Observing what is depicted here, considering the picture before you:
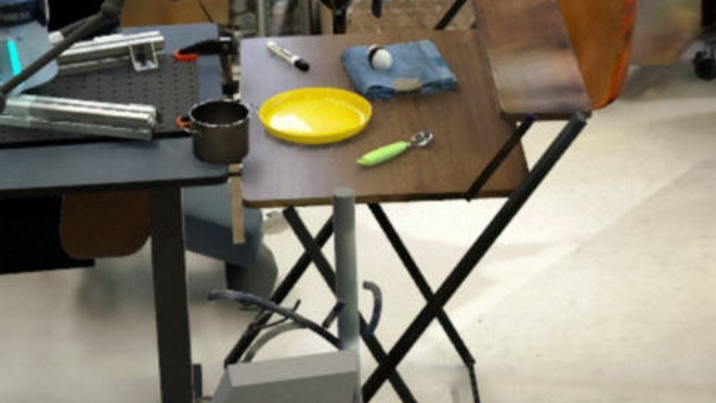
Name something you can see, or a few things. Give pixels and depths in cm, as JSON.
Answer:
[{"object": "blue towel", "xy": [430, 73], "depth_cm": 385.8}, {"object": "yellow plate", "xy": [300, 125], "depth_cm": 372.8}, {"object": "green handled spoon", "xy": [366, 161], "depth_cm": 359.4}, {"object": "steel pot", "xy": [229, 140], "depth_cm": 353.2}]

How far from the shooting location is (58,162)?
3.572 meters

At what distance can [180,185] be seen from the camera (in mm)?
3518

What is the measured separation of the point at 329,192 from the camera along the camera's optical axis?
138.93 inches

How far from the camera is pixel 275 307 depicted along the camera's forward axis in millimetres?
2673

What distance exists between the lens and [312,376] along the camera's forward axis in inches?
93.13

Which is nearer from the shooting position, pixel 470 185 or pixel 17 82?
pixel 17 82

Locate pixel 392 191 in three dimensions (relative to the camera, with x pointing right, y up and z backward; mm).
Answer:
(54, 16, -3528)

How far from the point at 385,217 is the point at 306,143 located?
1.918 ft

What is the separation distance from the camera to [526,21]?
377.6cm

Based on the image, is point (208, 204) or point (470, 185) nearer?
point (470, 185)

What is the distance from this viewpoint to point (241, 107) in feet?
11.771

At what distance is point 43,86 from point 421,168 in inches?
26.22

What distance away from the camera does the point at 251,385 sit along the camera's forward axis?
236.0 centimetres

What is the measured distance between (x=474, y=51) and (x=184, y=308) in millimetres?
672

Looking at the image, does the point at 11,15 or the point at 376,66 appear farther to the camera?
the point at 376,66

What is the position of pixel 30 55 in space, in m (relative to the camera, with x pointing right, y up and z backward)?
(-0.523, 0.233, -3.657)

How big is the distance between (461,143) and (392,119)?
0.470 feet
